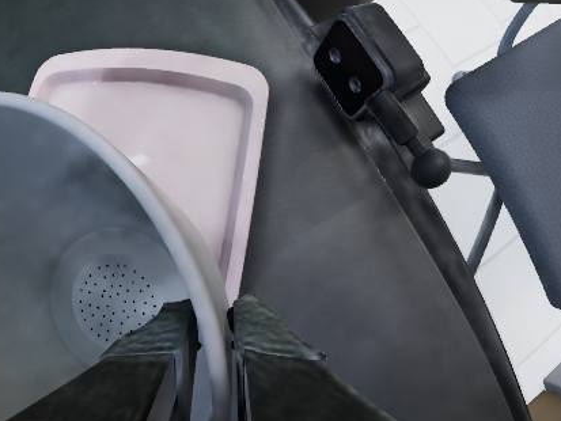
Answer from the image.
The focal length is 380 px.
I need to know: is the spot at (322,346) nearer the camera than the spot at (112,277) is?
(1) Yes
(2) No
2
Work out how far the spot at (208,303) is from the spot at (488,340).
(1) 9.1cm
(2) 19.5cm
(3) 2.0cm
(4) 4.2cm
2
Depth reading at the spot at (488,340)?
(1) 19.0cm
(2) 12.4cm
1
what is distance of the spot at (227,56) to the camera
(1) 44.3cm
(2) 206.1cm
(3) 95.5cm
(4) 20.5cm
4
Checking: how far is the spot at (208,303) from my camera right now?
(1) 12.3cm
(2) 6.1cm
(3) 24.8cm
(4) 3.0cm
2
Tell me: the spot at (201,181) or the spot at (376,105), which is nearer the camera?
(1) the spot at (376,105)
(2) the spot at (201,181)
1
